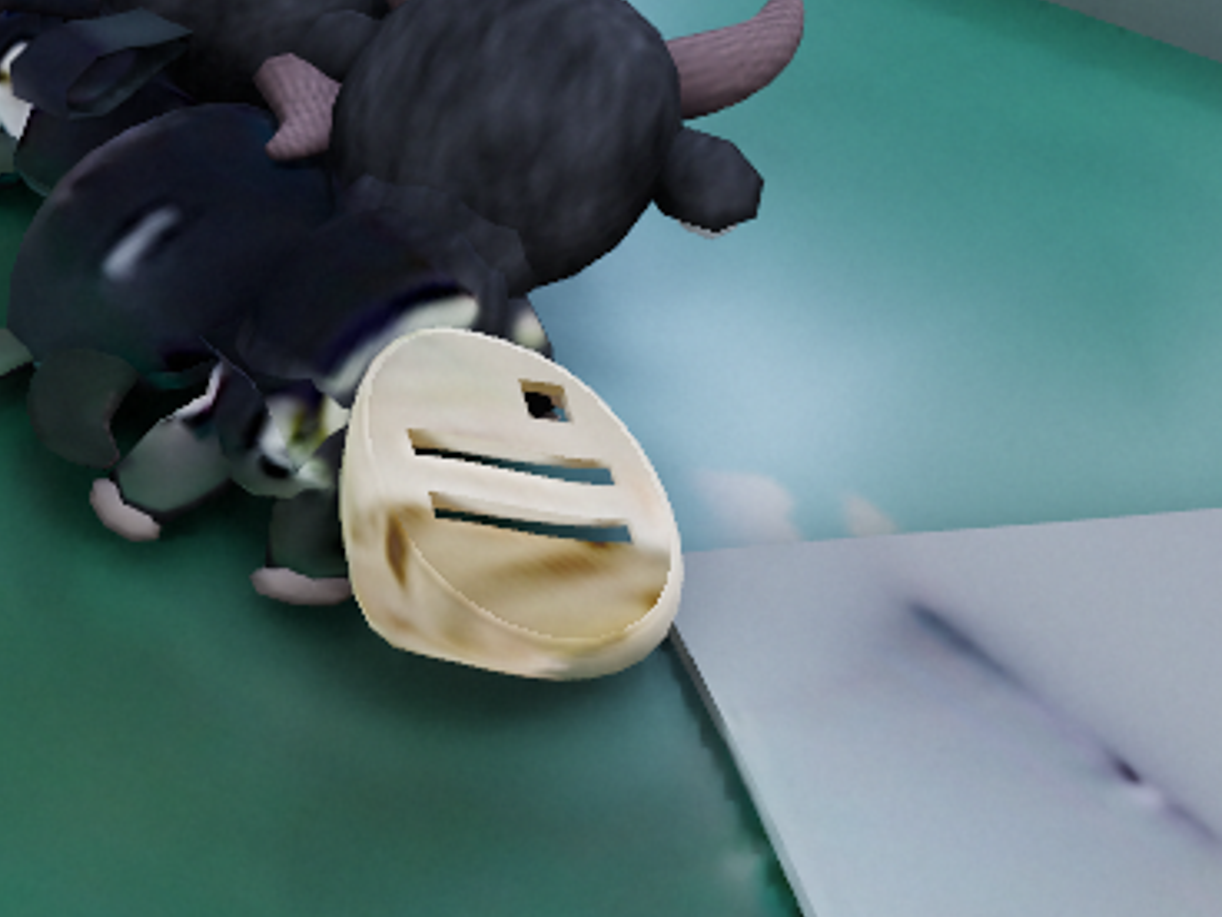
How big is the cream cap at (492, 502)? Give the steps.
Real size ≈ 5.7 cm
Edges: (342, 473), (680, 540)
Size in the image = √((680 - 342)² + (540 - 473)²) = 345 px
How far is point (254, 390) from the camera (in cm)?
21.7
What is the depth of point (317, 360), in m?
0.213
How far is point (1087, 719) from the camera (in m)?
0.212
